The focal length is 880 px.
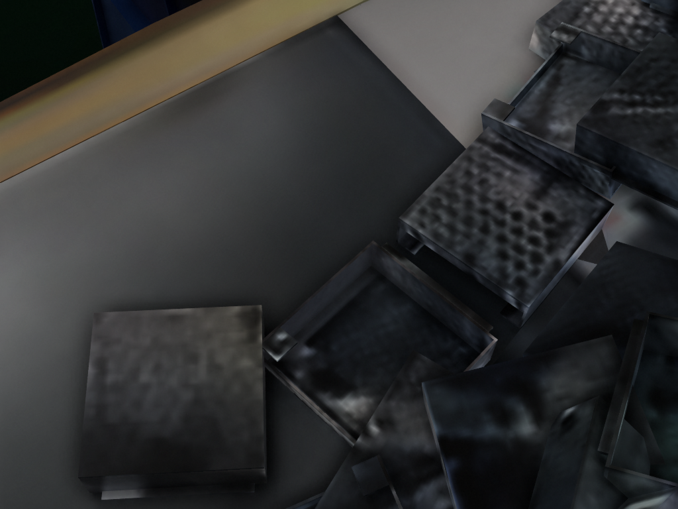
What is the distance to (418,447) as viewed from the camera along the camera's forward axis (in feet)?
0.64

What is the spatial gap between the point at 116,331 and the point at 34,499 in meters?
0.04

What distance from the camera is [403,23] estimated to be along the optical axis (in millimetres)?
293

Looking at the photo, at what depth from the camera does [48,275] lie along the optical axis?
240 mm

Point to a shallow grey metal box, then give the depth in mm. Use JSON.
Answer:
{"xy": [512, 221], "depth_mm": 237}

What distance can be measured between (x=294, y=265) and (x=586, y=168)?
0.275 ft

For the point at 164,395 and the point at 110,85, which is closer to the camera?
the point at 164,395

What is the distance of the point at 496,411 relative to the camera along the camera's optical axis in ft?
0.60

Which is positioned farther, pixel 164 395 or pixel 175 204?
pixel 175 204

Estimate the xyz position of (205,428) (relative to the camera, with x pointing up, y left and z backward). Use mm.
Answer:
(-41, 31, -205)

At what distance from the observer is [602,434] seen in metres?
0.17

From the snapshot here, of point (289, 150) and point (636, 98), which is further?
point (289, 150)

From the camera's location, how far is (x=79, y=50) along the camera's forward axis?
1321 millimetres

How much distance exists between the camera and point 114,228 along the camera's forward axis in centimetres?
24.8

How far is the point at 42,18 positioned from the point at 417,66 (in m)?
1.21

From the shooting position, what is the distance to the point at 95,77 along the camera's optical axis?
0.28 metres

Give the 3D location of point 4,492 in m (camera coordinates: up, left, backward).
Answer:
(-0.057, 0.079, -0.209)

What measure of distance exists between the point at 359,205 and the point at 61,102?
0.10 metres
